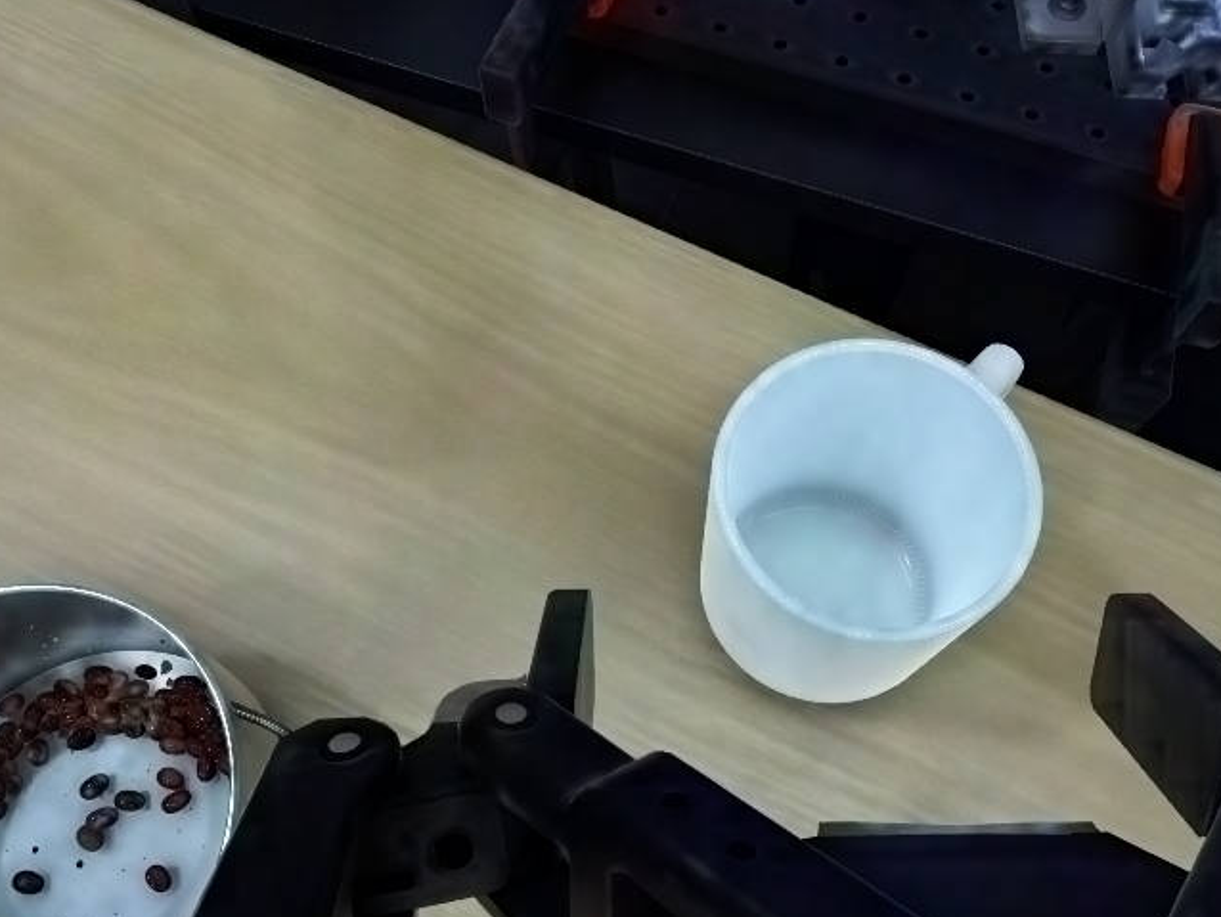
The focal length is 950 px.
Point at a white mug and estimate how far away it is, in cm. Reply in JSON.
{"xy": [911, 510], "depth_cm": 29.6}
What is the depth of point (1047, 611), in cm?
30.8
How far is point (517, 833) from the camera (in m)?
0.113
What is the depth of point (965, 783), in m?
0.288
